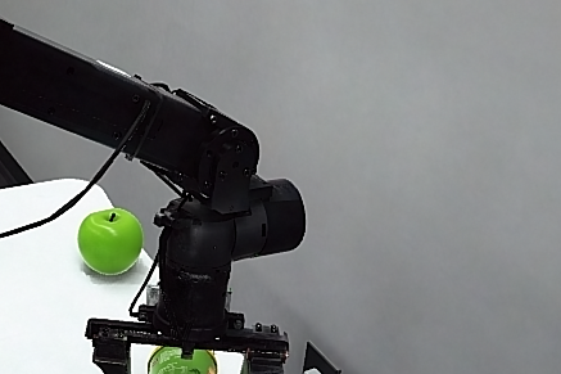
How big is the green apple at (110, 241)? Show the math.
Real size ~ 8.1 cm
Edges: (110, 208), (110, 274)
Size in pixels = 274 - 208 = 66 px
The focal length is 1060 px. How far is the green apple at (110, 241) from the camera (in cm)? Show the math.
Depth = focal length * real size / size in pixels = 1060 * 8.1 / 66 = 130.1 cm
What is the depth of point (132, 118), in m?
0.742
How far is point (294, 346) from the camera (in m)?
1.742
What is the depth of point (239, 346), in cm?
90.2
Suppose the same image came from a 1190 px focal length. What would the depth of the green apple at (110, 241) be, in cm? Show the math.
Depth = focal length * real size / size in pixels = 1190 * 8.1 / 66 = 146.0 cm
